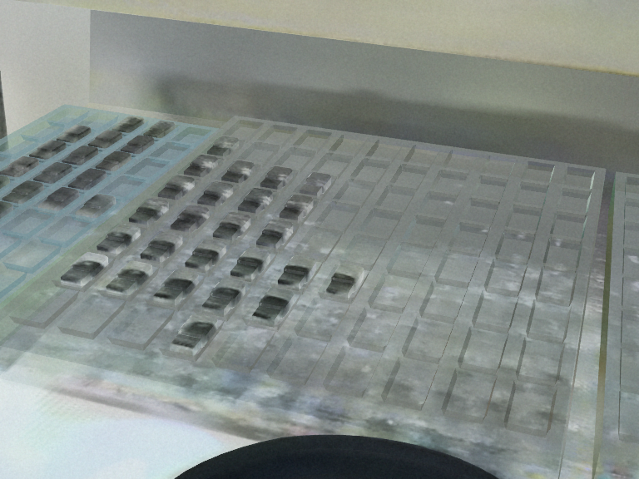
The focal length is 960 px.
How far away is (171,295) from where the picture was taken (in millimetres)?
498

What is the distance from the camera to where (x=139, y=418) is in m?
0.467

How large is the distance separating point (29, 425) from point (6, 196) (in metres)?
0.211

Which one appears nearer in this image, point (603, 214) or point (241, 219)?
point (241, 219)

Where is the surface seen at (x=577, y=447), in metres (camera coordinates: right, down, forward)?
(0.123, 0.099, 0.458)

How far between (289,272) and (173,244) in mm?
72

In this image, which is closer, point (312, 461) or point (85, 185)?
point (312, 461)

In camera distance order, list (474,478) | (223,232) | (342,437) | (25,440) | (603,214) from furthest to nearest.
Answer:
(603,214), (223,232), (25,440), (342,437), (474,478)

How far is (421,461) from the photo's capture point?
1.325ft

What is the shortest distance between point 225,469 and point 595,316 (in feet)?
0.873

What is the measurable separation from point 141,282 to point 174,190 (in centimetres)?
11.3

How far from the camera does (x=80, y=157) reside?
68.5cm

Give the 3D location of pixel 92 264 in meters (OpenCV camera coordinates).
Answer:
(-0.123, 0.014, 0.521)

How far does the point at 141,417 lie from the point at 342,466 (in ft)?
0.364

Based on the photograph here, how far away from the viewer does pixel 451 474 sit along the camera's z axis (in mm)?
397

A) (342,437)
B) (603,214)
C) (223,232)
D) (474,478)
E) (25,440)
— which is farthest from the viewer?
(603,214)

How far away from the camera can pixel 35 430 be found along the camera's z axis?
457mm

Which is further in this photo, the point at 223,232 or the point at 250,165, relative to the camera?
the point at 250,165

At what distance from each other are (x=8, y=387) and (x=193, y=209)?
6.24 inches

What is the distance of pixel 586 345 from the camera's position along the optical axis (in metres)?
0.537

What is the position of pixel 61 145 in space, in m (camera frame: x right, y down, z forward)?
(-0.188, -0.069, 0.702)

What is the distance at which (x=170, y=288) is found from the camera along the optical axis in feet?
1.652

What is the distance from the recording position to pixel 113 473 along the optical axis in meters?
0.432
